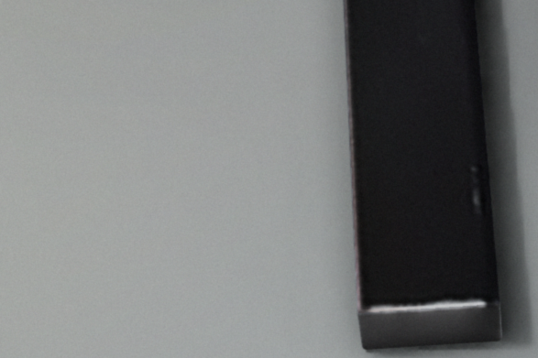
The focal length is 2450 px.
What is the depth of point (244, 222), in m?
0.755
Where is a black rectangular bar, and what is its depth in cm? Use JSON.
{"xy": [395, 53], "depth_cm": 75.6}
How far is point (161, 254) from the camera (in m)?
0.753
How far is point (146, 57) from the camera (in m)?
0.798
